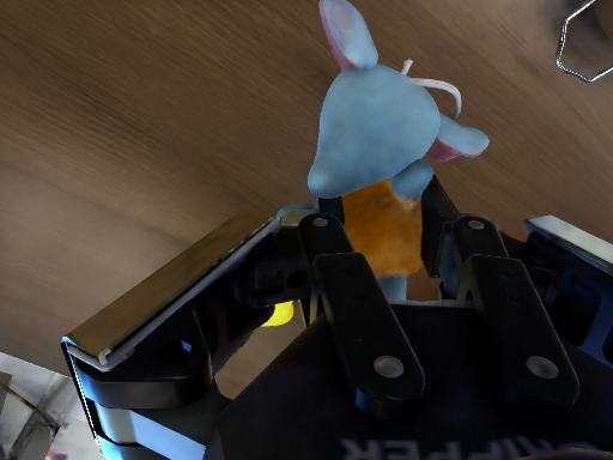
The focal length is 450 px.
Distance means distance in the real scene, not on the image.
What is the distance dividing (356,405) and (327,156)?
7.6 cm

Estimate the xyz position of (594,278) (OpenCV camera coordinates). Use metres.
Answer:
(0.068, 0.012, 0.108)

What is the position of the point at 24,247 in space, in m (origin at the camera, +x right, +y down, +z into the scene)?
(-0.174, 0.011, 0.280)

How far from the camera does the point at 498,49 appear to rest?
22.5 cm

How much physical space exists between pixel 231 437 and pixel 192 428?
12mm

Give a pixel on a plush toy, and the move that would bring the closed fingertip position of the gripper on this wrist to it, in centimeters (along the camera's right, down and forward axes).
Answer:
(368, 119), offset (-0.6, -2.0, -3.5)

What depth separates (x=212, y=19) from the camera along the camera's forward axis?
0.215 m

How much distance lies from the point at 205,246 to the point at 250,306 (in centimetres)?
2.6

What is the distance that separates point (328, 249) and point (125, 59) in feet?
0.561

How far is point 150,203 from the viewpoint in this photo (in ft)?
0.873

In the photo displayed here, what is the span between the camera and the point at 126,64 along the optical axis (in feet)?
0.736

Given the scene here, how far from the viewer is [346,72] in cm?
14.6

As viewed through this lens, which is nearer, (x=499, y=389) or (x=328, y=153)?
(x=499, y=389)

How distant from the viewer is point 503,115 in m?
0.243

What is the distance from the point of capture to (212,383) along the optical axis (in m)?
0.086

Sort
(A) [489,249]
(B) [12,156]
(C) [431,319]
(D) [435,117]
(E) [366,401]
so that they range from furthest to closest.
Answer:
1. (B) [12,156]
2. (D) [435,117]
3. (A) [489,249]
4. (C) [431,319]
5. (E) [366,401]

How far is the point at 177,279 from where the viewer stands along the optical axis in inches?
3.71

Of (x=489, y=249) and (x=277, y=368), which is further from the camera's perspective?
(x=489, y=249)
